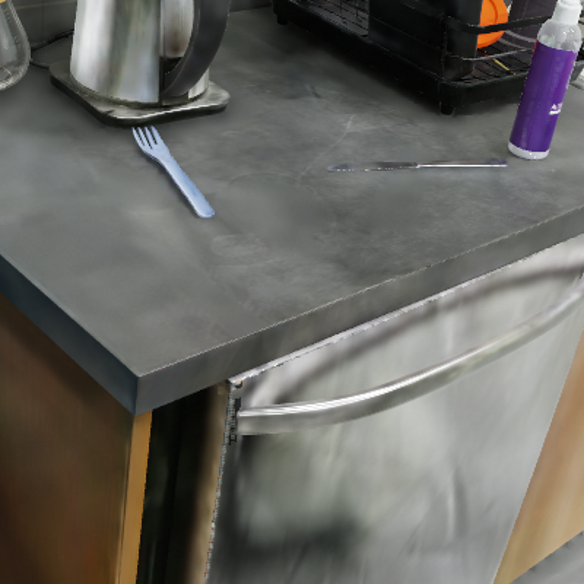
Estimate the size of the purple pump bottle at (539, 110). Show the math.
Real size ≈ 15.4 cm
Edges: (526, 158), (563, 24)
Apparent size = √((563 − 526)² + (158 − 24)²) = 139 px
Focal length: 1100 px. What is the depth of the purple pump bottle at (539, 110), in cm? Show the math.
Depth = focal length × real size ÷ apparent size = 1100 × 15.4 ÷ 139 = 121.9 cm
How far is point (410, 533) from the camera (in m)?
1.30
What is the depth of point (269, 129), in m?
1.23
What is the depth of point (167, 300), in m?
0.92
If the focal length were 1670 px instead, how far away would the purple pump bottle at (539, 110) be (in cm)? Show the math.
Depth = focal length × real size ÷ apparent size = 1670 × 15.4 ÷ 139 = 185.0 cm
